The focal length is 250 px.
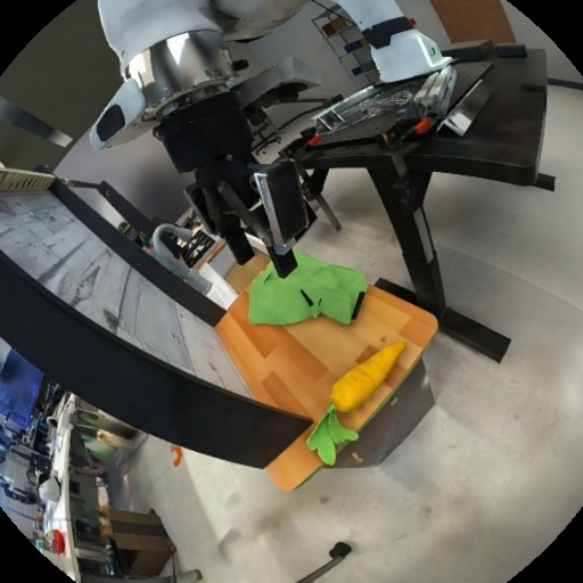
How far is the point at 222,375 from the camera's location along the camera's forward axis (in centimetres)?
34.7

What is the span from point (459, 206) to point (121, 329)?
1.414m

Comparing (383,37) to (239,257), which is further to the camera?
(383,37)

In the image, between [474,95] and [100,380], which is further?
[474,95]

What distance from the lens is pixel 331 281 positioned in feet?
1.319

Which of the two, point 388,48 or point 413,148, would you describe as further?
point 388,48

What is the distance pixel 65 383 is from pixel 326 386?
0.286 meters

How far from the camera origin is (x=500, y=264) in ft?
2.472

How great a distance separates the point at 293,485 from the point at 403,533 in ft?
2.018

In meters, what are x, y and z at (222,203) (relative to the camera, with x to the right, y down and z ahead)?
(-0.062, -0.080, 0.211)

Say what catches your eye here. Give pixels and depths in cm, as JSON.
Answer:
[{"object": "yellow plush carrot", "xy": [352, 382], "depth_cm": 25.0}, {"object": "angle bar", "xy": [460, 115], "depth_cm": 23.2}, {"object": "grey faucet", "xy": [185, 235], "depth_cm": 63.4}, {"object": "green cloth", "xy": [286, 303], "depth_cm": 43.2}]

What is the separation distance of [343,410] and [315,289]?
21.0cm

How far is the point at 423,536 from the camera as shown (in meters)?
0.395

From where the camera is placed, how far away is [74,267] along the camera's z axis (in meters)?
0.214

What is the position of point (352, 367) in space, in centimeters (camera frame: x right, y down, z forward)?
(7.8, 9.7, 30.3)

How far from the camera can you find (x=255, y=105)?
0.679 ft

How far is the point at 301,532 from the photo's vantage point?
58.1 centimetres

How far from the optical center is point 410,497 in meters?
0.507
